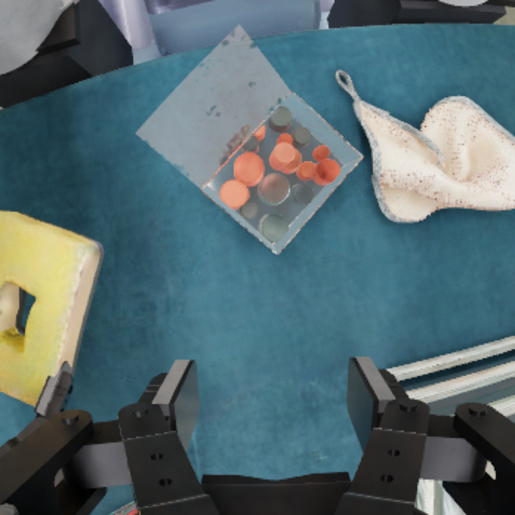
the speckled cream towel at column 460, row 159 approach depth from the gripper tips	26.7cm
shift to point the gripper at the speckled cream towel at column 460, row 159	18.9cm right / 10.7cm up
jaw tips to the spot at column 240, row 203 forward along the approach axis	24.5cm
